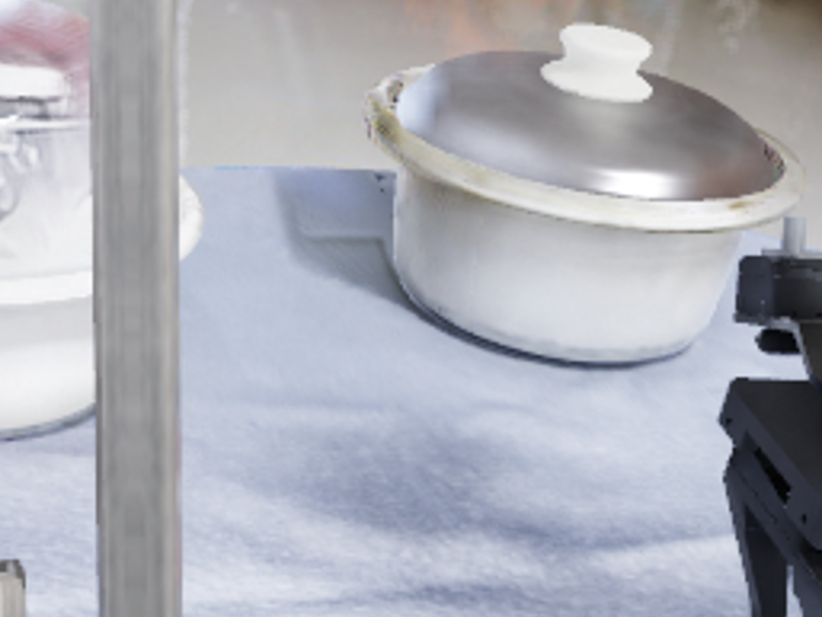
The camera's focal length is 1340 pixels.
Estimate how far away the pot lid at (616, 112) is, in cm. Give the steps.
Physical size ≈ 17.3 cm
Opposite edges: (419, 80), (758, 136)
Apparent size = sqrt((758 - 419)^2 + (136 - 80)^2) = 344 px
Depth = focal length * physical size / apparent size = 1340 * 17.3 / 344 = 67.4 cm
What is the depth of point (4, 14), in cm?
53.4
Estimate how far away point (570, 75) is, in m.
0.677
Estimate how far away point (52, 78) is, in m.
0.497
